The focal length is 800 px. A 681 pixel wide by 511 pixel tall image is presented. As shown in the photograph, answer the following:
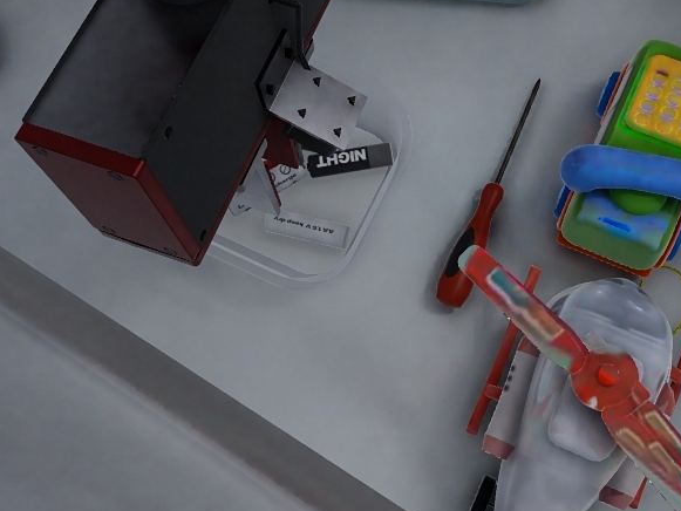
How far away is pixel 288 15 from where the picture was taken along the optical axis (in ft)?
1.04

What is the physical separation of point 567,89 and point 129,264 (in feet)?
0.92

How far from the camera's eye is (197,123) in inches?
10.71

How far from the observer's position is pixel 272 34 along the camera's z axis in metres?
0.31

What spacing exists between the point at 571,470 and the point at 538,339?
6.2 centimetres

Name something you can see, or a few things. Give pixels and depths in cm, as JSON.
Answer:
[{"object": "black battery", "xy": [344, 159], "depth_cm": 46.6}, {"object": "blue toy handset", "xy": [613, 170], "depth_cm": 37.1}]

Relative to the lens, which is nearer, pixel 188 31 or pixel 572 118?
pixel 188 31

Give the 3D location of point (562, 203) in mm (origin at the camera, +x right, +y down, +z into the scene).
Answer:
(121, -29, 433)

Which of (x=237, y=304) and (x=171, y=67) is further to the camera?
(x=237, y=304)

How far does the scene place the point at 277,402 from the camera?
17.84 inches

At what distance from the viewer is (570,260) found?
44.7 centimetres

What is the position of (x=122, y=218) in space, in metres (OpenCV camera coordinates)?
(-0.076, -0.013, 0.290)

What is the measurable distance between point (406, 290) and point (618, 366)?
157mm

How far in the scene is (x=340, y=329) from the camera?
0.46 meters

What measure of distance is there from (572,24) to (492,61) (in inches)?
2.15

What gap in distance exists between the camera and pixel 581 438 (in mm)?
336

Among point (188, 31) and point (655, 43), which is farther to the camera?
point (655, 43)

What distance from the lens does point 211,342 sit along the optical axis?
18.40 inches
